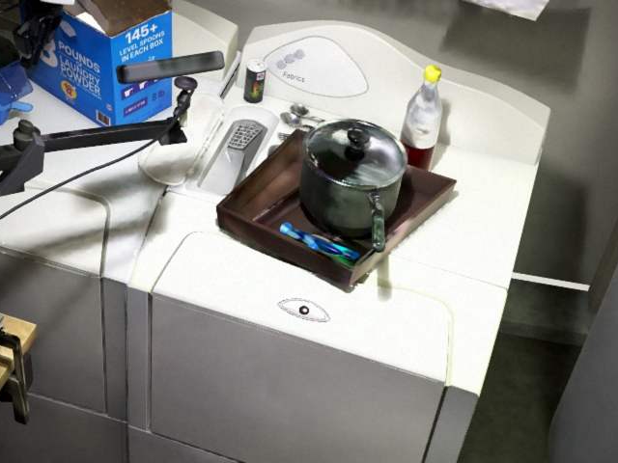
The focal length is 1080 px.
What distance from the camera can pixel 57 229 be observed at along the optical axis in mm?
2060

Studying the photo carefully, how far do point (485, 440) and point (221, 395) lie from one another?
3.376 ft

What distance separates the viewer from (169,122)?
1701 millimetres

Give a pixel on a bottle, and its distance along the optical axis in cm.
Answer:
[427,101], 207.6 cm

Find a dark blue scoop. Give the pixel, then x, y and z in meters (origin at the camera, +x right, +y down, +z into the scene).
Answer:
[3, 85], at (-0.592, -0.283, 2.071)

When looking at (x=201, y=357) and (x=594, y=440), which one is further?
(x=594, y=440)

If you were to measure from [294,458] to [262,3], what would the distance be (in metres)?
1.19

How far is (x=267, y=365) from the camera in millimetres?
2051

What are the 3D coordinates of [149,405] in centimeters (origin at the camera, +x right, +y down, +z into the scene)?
(-33.9, 37.0, 227.4)

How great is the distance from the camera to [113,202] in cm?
207.8

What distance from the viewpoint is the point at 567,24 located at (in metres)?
2.68

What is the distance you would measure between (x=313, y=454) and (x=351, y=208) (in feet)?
1.81

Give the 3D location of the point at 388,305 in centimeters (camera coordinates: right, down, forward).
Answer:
(14.5, 13.5, 196.8)

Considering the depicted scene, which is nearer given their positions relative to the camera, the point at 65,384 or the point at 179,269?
the point at 179,269

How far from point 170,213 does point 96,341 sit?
329 mm

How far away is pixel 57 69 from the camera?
7.273 ft

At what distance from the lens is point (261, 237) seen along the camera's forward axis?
1.99 metres

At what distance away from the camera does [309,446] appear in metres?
2.17

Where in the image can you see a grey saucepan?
(326, 203)

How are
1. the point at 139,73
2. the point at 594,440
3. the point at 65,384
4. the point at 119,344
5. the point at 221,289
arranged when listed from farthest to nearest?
the point at 594,440
the point at 65,384
the point at 119,344
the point at 221,289
the point at 139,73
